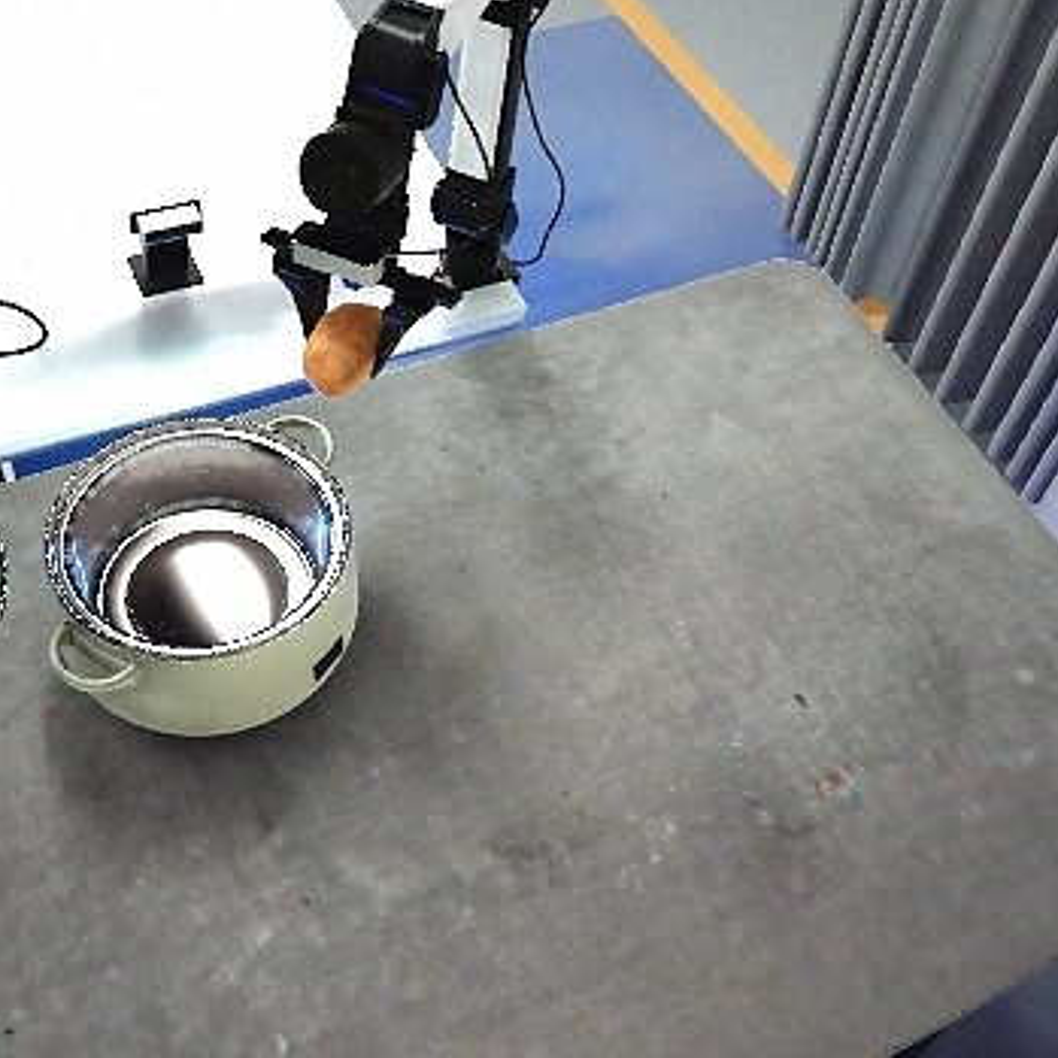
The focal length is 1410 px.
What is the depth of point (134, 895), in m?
1.063
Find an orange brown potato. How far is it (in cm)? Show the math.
Location: (338, 350)
Endpoints: (342, 303), (342, 396)
Apparent size = 396 - 303 = 93 px
Actual size ~ 7.7 cm
Depth = focal length * actual size / apparent size = 1410 * 7.7 / 93 = 116.7 cm
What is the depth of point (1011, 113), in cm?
220.6
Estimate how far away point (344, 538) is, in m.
1.134
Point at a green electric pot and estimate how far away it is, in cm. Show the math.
Location: (174, 525)
Endpoints: (191, 418), (210, 736)
Apparent size = sqrt((210 - 191)**2 + (736 - 418)**2) = 319 px
Actual size ~ 26.8 cm
Depth = focal length * actual size / apparent size = 1410 * 26.8 / 319 = 118.5 cm
